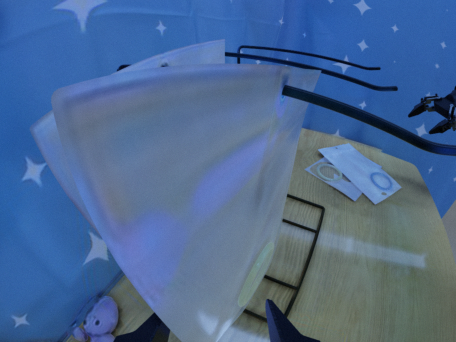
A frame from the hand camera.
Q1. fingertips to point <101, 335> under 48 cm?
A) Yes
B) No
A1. A

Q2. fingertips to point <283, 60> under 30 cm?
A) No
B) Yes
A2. B

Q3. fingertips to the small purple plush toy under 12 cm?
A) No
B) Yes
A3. A

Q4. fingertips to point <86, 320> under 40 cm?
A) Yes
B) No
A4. A

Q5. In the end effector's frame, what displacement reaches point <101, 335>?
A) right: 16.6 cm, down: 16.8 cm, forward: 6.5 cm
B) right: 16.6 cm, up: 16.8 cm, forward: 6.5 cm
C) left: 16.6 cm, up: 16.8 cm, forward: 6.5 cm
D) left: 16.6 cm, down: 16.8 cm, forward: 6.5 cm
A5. D

